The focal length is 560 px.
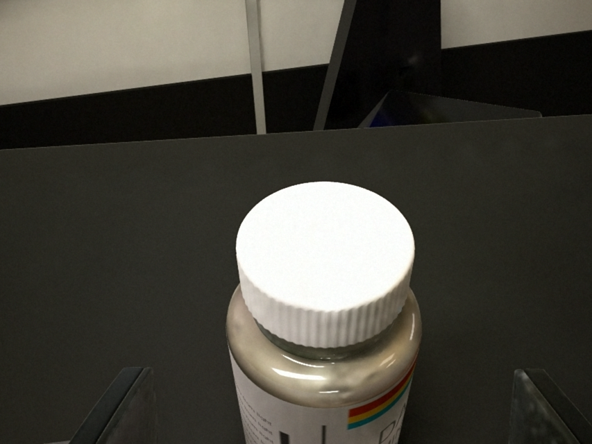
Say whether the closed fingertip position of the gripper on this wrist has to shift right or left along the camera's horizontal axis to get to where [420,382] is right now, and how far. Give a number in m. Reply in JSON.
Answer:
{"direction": "right", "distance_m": 0.040}

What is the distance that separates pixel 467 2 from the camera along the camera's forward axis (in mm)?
1261

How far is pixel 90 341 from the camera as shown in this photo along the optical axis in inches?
9.26

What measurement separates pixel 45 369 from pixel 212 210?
109 millimetres

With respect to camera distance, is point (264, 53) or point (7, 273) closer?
point (7, 273)

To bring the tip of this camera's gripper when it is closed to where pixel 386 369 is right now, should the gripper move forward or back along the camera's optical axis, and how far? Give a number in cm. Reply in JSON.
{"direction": "back", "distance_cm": 2.0}

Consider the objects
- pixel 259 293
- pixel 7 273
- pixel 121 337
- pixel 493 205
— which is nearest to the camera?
pixel 259 293

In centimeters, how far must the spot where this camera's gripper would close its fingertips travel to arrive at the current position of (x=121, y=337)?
12.2

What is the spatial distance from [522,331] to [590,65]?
58.19 inches

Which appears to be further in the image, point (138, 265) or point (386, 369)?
point (138, 265)

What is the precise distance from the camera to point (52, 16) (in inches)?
42.56

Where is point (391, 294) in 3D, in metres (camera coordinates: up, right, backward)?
(-0.015, 0.020, -0.114)

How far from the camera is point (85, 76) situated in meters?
1.174

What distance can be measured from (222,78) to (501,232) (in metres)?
1.051

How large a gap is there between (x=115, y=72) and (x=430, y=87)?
2.210 ft

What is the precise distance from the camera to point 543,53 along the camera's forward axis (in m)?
1.394

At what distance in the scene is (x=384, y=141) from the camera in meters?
0.335

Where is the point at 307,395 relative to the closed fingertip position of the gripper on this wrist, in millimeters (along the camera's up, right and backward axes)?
(2, -7, 23)

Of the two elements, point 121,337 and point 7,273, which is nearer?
point 121,337

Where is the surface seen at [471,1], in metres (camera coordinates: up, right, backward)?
(0.504, 0.402, -1.263)

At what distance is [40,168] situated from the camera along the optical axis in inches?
12.68

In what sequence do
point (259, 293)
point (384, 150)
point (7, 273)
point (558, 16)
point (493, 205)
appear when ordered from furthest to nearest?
point (558, 16), point (384, 150), point (493, 205), point (7, 273), point (259, 293)

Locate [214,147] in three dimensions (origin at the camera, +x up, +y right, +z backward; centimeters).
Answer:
(4.4, -4.8, -33.4)

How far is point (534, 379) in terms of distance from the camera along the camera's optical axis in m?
0.124

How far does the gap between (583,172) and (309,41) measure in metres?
1.007

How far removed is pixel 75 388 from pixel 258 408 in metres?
0.113

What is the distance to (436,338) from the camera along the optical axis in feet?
0.759
